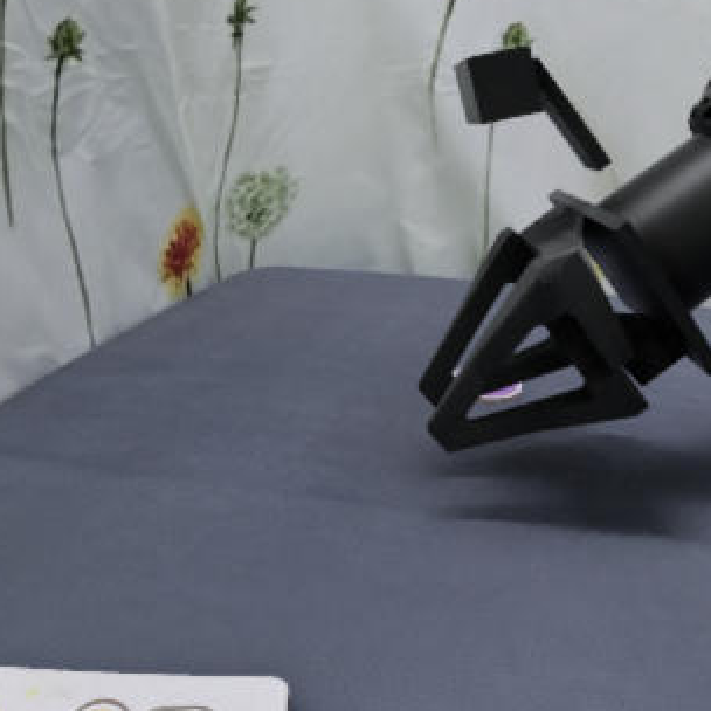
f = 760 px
camera depth of the point at (302, 281) (inches): 28.2
the point at (260, 330) range from camera (inches): 22.1
nearer the camera, the point at (389, 585) or the point at (473, 518): point at (389, 585)
the point at (302, 281) to the point at (482, 83) dist (inches): 18.9
depth of the point at (504, 340) (inches): 10.3
the point at (176, 623) camera range (inches): 9.4
depth reading for the point at (482, 83) (inches): 9.7
